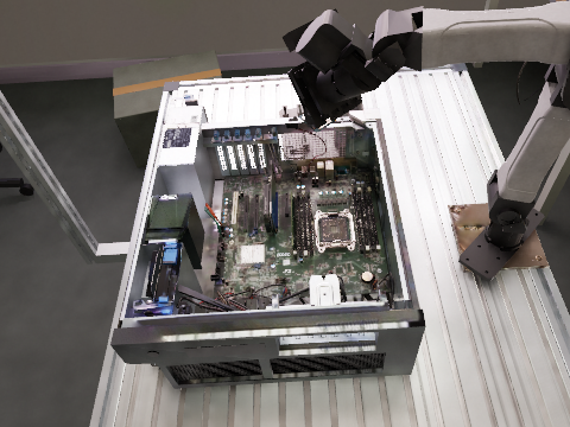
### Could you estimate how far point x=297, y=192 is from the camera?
101.7 centimeters

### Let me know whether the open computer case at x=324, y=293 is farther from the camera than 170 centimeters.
no

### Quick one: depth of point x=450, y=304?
87.4 centimeters

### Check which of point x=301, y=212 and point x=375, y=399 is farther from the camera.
point x=301, y=212

